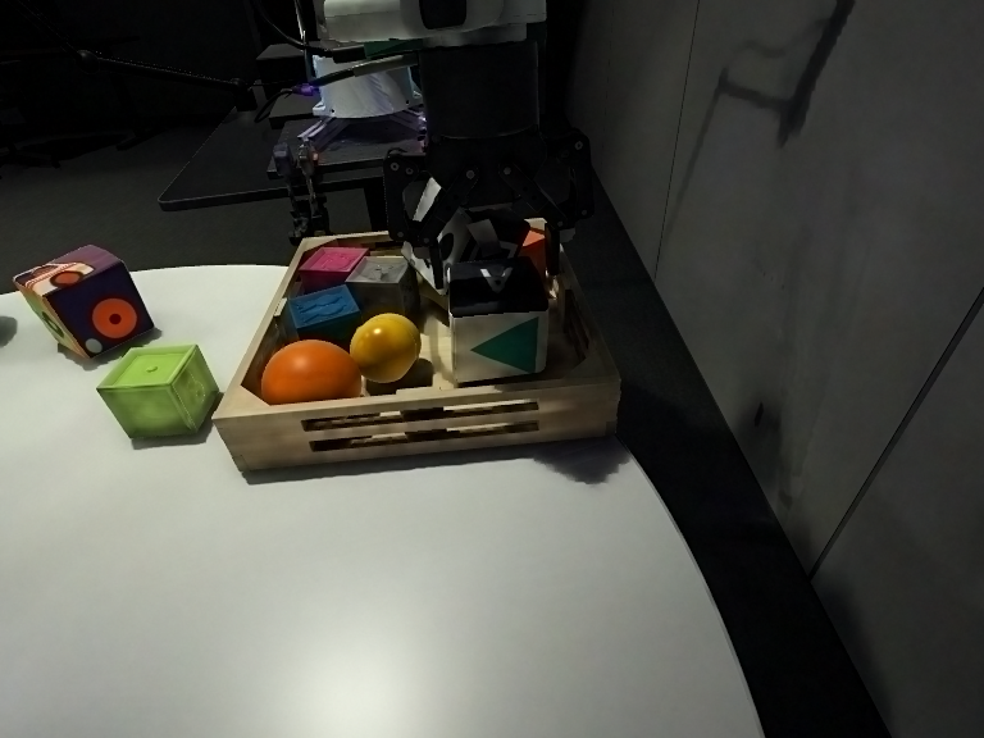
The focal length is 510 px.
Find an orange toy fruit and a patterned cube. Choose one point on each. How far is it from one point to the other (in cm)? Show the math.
Orange toy fruit: at (313, 364), depth ≈ 36.3 cm
Patterned cube: at (486, 311), depth ≈ 38.5 cm
Gap across the image ≈ 12.8 cm
Depth gap = 38.5 - 36.3 = 2.2 cm
Straight-line distance = sqrt(gap across the image^2 + depth gap^2) = sqrt(12.8^2 + 2.2^2) = 13.0 cm
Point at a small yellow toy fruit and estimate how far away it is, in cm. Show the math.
Position in the image: (391, 336)
Edge pixels: (370, 319), (403, 376)
Size in the image = sqrt((403 - 370)^2 + (376 - 319)^2) = 66 px
True size ≈ 5.5 cm
Distance = focal length * true size / size in the image = 510 * 5.5 / 66 = 42.5 cm
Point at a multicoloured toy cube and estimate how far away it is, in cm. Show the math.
Position in the image: (76, 314)
Edge pixels: (60, 256), (107, 350)
Size in the image = sqrt((107 - 60)^2 + (350 - 256)^2) = 105 px
True size ≈ 10.3 cm
Distance = focal length * true size / size in the image = 510 * 10.3 / 105 = 50.0 cm
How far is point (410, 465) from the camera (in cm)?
37.4
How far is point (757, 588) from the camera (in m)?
1.042
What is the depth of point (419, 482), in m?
0.362
